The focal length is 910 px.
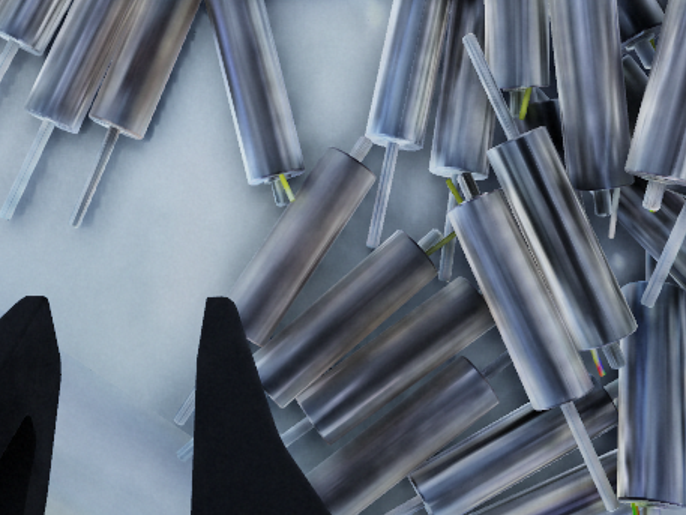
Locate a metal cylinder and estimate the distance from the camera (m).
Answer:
(569, 271), 0.208 m

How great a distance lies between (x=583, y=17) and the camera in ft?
0.669

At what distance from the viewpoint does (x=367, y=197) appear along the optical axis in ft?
0.770

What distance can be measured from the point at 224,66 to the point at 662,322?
4.71 inches

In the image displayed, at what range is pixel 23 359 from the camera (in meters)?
0.101

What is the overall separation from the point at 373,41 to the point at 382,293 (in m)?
0.067

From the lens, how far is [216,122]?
9.15 inches

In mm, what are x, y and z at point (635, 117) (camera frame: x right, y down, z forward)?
(70, -34, 226)

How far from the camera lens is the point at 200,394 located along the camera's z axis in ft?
0.295

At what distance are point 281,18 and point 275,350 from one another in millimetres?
86

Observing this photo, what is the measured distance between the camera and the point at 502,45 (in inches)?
8.35

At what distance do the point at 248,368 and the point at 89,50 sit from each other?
14.5 cm

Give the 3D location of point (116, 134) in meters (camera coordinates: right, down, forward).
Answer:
(-0.056, -0.031, 0.222)

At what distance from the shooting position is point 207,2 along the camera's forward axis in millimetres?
222

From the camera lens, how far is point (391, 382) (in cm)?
21.9
